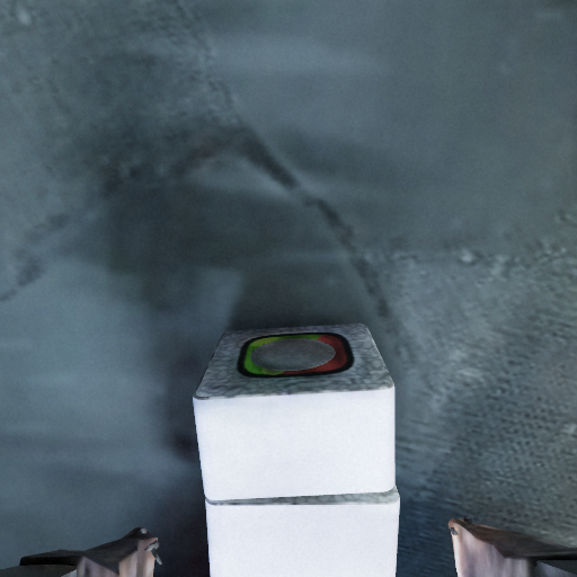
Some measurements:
Measured left/right from the fingertips, point (398, 429) sits 26 millimeters right.
The gap between the jaw tips and point (425, 555) is about 52 millimeters.
The horizontal and vertical correction to target point (422, 418) is 32 millimeters right and 22 millimeters up.
The approach depth from the fingertips to point (398, 429) is about 21 millimeters.
In the wrist camera image, pointing straight at point (398, 429) requires the gripper to move up.
